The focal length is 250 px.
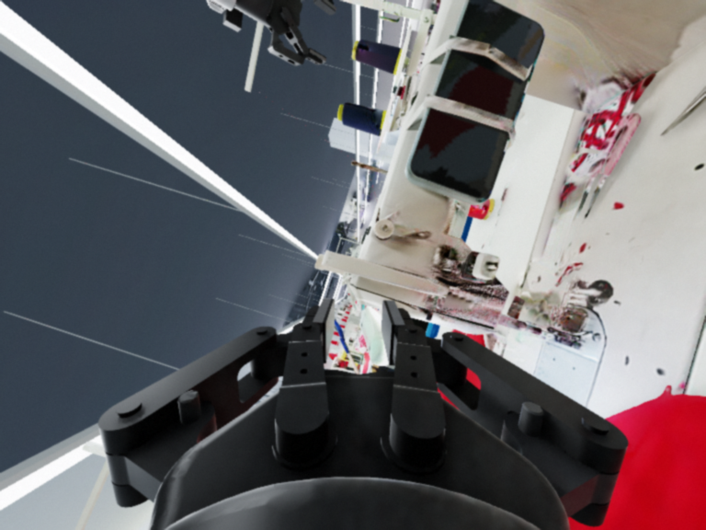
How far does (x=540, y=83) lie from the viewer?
0.930ft

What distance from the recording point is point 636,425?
0.544ft

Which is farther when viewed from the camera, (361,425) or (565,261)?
(565,261)

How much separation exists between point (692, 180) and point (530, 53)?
0.153 m

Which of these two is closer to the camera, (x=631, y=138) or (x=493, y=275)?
(x=493, y=275)

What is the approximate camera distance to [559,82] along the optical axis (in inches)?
10.86

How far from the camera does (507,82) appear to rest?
20.3cm

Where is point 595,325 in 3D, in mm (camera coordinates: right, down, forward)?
(214, 53, 223)

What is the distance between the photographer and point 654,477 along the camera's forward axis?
0.148 metres

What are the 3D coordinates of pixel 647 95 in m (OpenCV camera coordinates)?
(0.281, -0.162, 0.241)

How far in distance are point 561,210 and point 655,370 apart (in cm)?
20.0

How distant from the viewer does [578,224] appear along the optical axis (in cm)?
27.5

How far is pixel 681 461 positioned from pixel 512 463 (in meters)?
0.182

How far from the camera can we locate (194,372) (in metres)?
0.082

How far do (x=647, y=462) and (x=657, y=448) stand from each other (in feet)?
0.036

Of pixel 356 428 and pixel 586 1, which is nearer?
pixel 356 428

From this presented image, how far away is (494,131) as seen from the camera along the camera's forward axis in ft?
0.662
